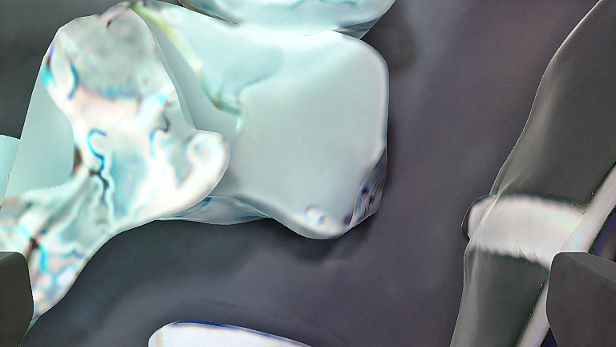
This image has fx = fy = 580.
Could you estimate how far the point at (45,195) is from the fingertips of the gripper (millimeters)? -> ~104 millimeters
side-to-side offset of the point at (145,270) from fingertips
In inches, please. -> 1.8 inches left
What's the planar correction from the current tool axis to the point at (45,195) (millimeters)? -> 70 millimeters left, 13 millimeters down
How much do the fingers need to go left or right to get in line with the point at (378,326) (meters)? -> 0.024 meters right
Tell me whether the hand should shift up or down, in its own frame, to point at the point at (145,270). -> down
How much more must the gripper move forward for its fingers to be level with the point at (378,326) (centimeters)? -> ~8.1 centimeters
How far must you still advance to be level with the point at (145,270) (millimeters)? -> ~82 millimeters
